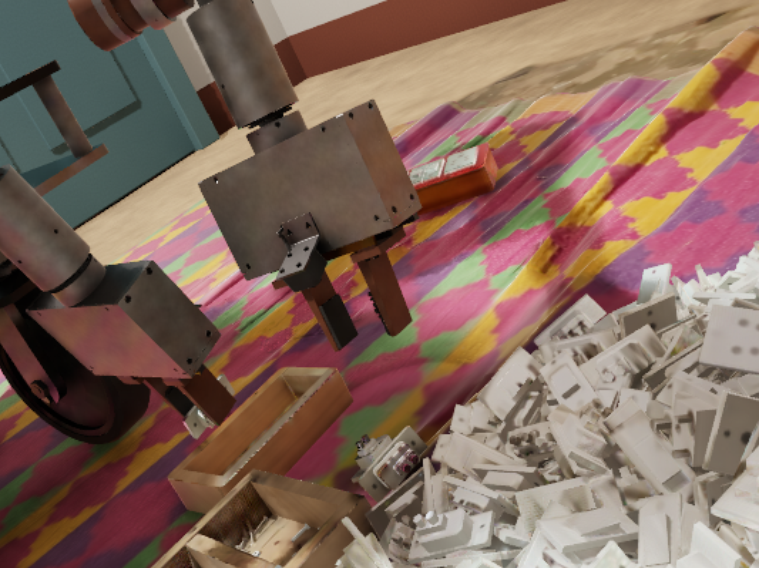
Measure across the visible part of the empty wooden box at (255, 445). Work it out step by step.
Real size ≈ 17.8 cm
Opposite edges: (189, 509), (337, 368)
Size in the image = √((337 − 189)² + (509 − 368)²) = 204 px
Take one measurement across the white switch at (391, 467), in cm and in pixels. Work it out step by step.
Real size ≈ 5.6 cm
Opposite edges: (368, 493), (419, 437)
Size in the image = √((419 − 368)² + (493 − 437)²) = 76 px
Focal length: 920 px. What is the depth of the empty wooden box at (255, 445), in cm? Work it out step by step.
Depth = focal length × real size ÷ size in the image = 920 × 17.8 ÷ 204 = 80.3 cm
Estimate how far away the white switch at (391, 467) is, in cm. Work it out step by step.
Depth = focal length × real size ÷ size in the image = 920 × 5.6 ÷ 76 = 67.8 cm
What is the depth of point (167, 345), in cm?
66.4
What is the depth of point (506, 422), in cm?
61.0
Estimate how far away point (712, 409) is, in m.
0.489
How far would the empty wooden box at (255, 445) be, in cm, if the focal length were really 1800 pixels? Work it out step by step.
Depth = focal length × real size ÷ size in the image = 1800 × 17.8 ÷ 204 = 157.1 cm
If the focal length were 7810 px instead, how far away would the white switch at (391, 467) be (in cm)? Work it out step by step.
Depth = focal length × real size ÷ size in the image = 7810 × 5.6 ÷ 76 = 575.5 cm
